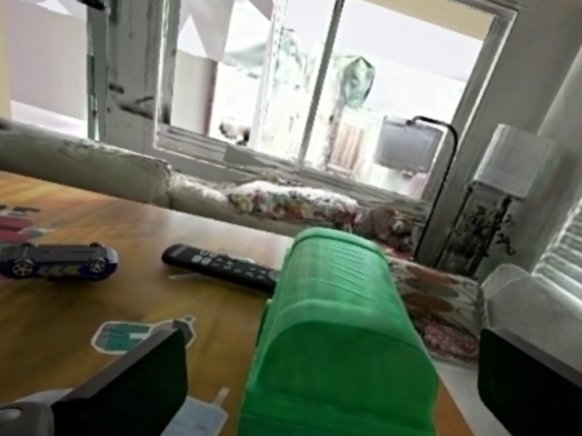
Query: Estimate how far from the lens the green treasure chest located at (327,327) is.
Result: The green treasure chest located at (327,327) is at a depth of 10.9 centimetres.
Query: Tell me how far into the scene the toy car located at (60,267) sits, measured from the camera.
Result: The scene depth at the toy car located at (60,267) is 23.7 centimetres.
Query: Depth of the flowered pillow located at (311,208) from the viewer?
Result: The z-distance from the camera to the flowered pillow located at (311,208) is 141.1 centimetres.
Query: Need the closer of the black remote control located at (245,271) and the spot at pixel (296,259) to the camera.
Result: In the comparison between the black remote control located at (245,271) and the spot at pixel (296,259), the closer to the camera is the spot at pixel (296,259).
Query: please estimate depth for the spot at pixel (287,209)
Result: The camera's distance to the spot at pixel (287,209) comes out to 141.1 centimetres.
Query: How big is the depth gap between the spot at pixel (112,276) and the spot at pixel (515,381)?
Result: The spot at pixel (112,276) sits deeper in the scene than the spot at pixel (515,381), by 20.9 centimetres.
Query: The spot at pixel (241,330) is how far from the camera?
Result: The spot at pixel (241,330) is at a depth of 24.0 centimetres.
